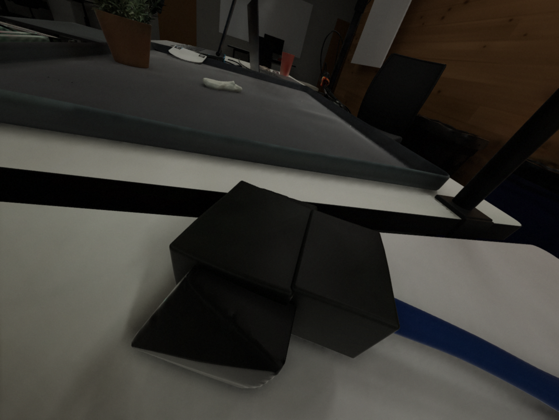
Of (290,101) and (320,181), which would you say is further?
(290,101)

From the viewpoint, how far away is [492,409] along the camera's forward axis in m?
0.096

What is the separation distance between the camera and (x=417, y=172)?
0.263 meters

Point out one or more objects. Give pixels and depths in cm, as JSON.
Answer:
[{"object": "pale curved flat sheet", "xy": [183, 54], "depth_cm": 72.4}, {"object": "potted plant", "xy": [130, 46], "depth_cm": 40.2}, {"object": "dark grey slab", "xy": [232, 120], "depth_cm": 31.1}, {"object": "red tapered container", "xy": [284, 71], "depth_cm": 132.2}]

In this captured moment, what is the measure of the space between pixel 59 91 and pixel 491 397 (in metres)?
0.456

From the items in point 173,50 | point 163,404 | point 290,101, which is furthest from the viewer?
point 173,50

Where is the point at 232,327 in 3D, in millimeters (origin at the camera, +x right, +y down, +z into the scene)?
(-14, 36, 60)

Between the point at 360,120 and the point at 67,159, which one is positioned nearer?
the point at 67,159

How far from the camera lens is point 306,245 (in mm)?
86

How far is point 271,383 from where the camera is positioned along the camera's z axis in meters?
0.084

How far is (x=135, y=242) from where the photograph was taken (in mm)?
118

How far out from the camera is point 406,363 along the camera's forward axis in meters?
0.103

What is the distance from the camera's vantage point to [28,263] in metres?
0.096

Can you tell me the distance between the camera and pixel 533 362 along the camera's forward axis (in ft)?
0.401

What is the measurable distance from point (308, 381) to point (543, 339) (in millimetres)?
179

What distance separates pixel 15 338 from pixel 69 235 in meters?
0.053

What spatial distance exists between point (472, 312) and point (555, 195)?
1387 millimetres

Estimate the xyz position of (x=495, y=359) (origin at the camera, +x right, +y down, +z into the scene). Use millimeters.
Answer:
(98, 68, 90)
